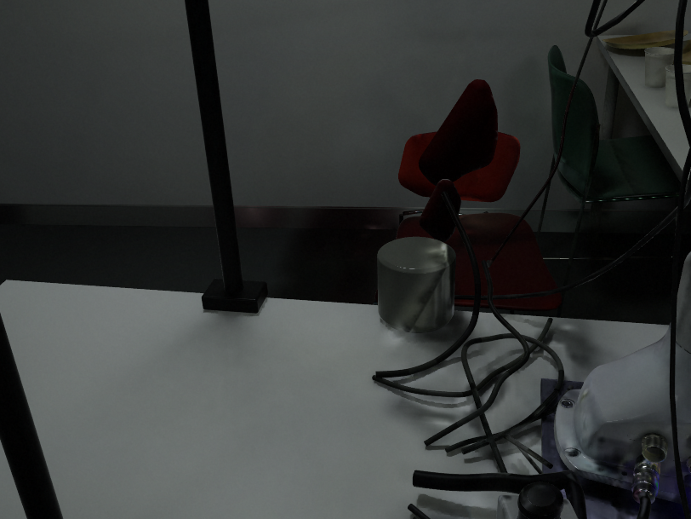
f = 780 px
- Is the distance from the camera to point <562, 98> greater than the distance to point <220, 110>? Write 1 for yes and 0 for no.
- 1
- Less than 53 cm from the camera: is that where point <682, 291> is? Write 1 for yes and 0 for no.
- 0
- Point <456, 242> vs point <451, 185>: is the first one farther from the camera? Write 1 for yes and 0 for no.
- 1
- If I drew a straight line from point <227, 200> to point <562, 98>, how long would it be?
- 141.2 cm.
- How far back from the lens is point <681, 301>?
- 77.3 cm.
- Estimate the distance between the camera and point <227, 200>.
- 112.9 cm.
